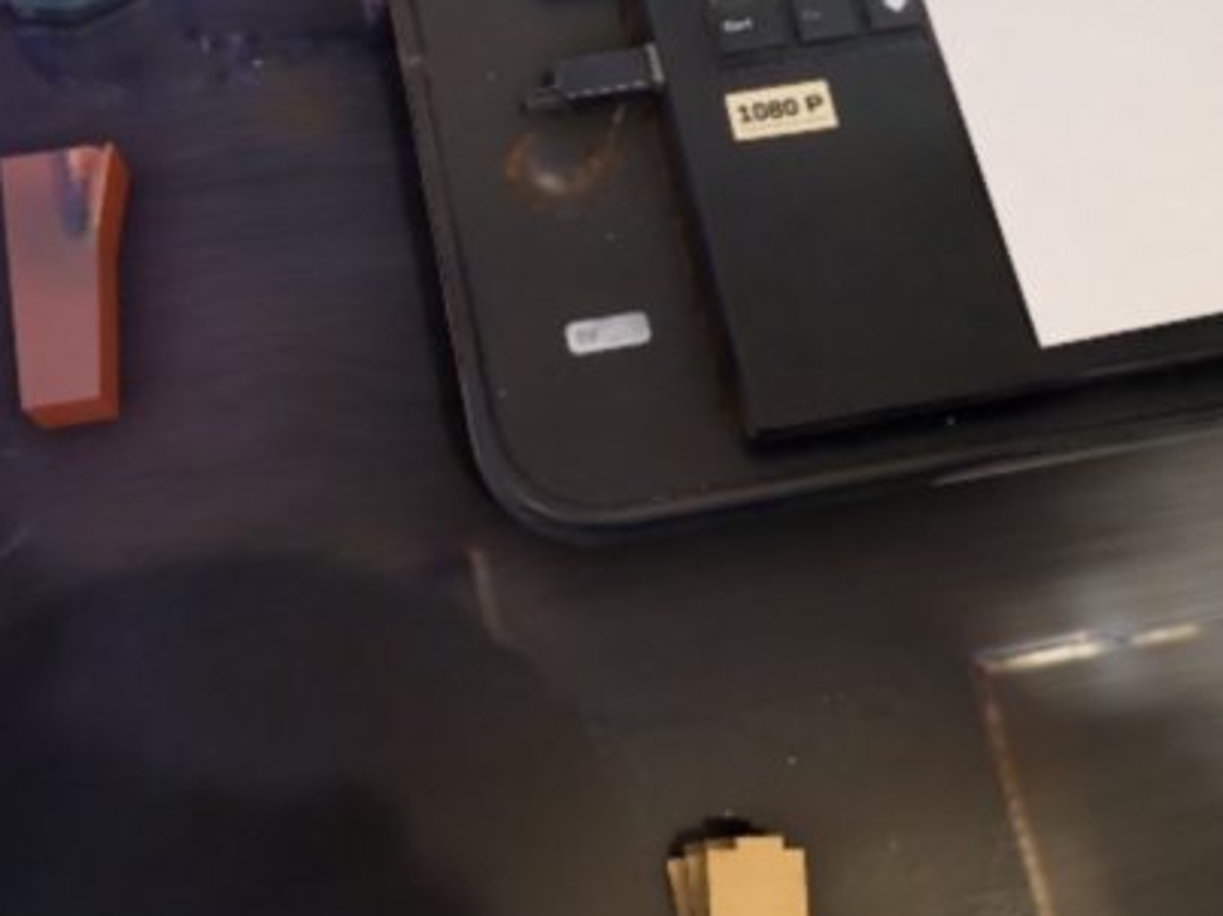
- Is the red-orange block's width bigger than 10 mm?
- Yes.
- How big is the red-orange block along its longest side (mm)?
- Roughly 70 mm.
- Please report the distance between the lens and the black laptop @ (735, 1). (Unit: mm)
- Roughly 296 mm.
